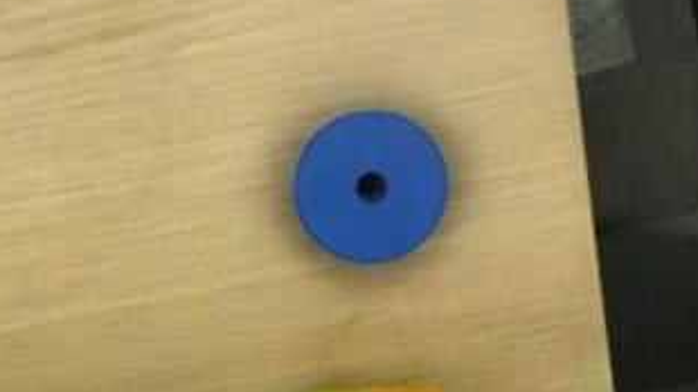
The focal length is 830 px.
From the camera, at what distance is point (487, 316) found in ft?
0.706

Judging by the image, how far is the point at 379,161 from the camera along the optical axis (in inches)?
7.74

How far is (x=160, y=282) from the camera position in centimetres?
20.6

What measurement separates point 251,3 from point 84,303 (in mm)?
85

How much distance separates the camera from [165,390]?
0.209 m

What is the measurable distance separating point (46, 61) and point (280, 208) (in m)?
0.067

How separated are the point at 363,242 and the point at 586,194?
0.060 m

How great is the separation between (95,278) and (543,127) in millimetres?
118

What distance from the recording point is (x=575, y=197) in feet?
0.701

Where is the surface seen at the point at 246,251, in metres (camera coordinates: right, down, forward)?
(-0.026, 0.014, 0.207)

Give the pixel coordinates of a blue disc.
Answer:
[336, 228]

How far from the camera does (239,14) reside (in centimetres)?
20.0

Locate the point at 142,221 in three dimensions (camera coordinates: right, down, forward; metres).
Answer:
(-0.051, 0.006, 0.203)

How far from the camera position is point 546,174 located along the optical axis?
0.212 m

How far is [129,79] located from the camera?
0.652ft
